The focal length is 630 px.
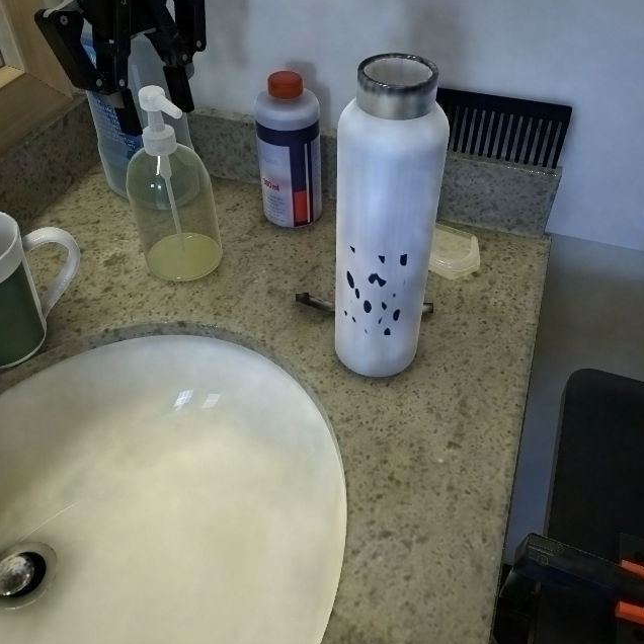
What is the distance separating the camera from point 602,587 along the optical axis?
1.216 ft

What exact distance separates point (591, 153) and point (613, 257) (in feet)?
0.420

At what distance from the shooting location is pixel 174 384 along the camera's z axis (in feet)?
2.056

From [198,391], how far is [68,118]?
350mm

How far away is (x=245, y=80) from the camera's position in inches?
26.82

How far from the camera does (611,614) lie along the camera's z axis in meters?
0.395

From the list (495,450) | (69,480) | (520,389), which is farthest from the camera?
(69,480)

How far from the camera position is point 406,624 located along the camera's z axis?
39.5cm

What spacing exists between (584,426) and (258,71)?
47.8 cm

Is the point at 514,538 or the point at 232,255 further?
the point at 514,538

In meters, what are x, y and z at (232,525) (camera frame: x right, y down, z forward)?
(-0.083, 0.188, 0.580)

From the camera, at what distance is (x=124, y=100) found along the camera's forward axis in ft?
1.633

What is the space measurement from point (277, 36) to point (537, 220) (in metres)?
0.325

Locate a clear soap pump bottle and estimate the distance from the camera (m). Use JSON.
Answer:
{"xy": [183, 202], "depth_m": 0.559}

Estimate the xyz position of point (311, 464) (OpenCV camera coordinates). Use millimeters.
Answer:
(-10, 127, 561)

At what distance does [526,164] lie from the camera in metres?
0.626

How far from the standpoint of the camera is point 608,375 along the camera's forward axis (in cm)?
53.5

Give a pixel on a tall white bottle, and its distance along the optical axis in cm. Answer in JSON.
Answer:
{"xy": [375, 215], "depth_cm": 41.6}

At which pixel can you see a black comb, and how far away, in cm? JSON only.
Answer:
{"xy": [487, 99], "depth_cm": 60.1}

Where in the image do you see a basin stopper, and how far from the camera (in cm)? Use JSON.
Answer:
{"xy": [18, 577], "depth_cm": 55.8}

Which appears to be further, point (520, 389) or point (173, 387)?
point (173, 387)
